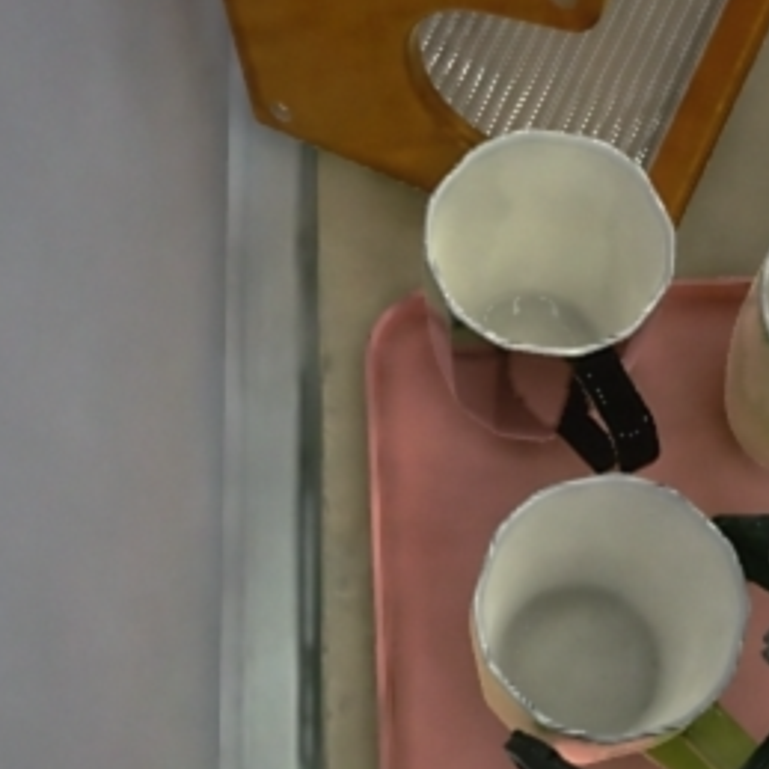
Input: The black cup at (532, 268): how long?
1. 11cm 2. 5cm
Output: 1
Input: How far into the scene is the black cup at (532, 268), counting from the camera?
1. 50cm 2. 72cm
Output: 1
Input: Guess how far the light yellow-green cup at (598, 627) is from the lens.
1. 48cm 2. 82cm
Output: 1
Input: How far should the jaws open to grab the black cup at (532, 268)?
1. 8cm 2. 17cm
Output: 1
